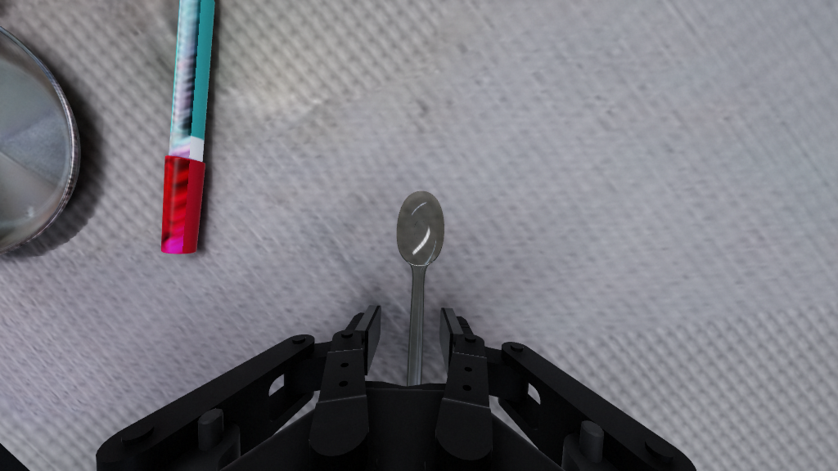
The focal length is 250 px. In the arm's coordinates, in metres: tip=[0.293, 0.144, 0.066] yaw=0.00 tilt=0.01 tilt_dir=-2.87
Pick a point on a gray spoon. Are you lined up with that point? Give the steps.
Gray spoon: pixel (422, 222)
Spot straight below the gripper: (410, 319)
Offset right in the picture: about 0.005 m
Offset up in the picture: about 0.062 m
Picture right, in the arm's axes = (cos(yaw), sin(yaw)) = (cos(0.00), sin(0.00)) = (1.000, 0.000)
Picture up, in the arm's axes = (-sin(yaw), cos(yaw)) = (0.000, 1.000)
Move = offset right * picture right + offset up * picture up = 0.005 * (1.000, 0.000) + 0.062 * (0.000, 1.000) = (0.005, 0.062) m
Goal = tip + move = (0.293, 0.144) + (0.005, 0.062) = (0.298, 0.206) m
Distance to move = sqrt(0.005^2 + 0.062^2) = 0.062 m
Lined up (within 0.02 m)? 0.062 >= 0.02, so no
